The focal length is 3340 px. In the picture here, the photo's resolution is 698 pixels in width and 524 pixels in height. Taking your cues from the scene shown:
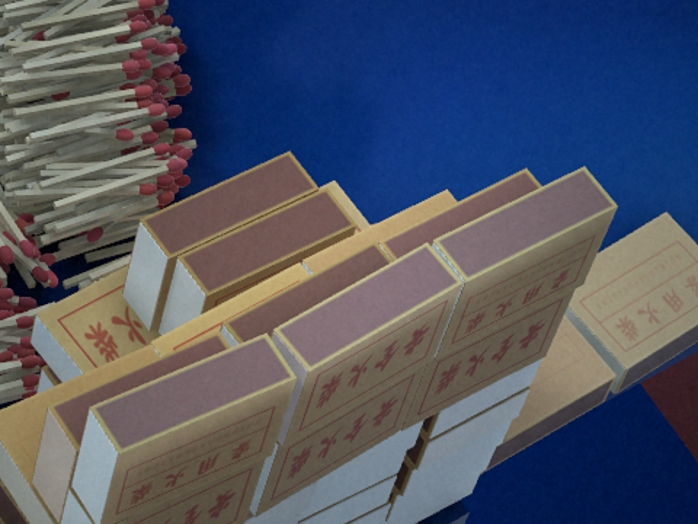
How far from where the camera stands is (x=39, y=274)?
962 mm

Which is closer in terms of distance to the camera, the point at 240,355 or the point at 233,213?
the point at 240,355

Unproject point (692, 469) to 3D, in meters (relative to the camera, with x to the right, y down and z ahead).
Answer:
(0.175, 0.105, 1.695)

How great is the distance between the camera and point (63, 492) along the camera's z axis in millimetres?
819

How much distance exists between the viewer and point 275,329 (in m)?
0.806

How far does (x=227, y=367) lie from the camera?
79.7cm

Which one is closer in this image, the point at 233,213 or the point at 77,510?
the point at 77,510

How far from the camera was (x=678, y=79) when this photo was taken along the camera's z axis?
1.066m

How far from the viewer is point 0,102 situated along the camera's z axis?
39.15 inches

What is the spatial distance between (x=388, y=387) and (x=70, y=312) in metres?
0.106

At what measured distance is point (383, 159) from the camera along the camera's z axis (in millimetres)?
1025

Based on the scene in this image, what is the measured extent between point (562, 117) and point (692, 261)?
72 millimetres

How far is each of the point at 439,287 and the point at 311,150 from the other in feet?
0.674

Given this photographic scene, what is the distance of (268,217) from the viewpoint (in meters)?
0.897

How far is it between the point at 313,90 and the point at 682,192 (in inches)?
4.70

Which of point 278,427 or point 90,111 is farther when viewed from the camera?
point 90,111

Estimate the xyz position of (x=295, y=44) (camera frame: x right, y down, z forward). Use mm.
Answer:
(-17, -68, 1044)
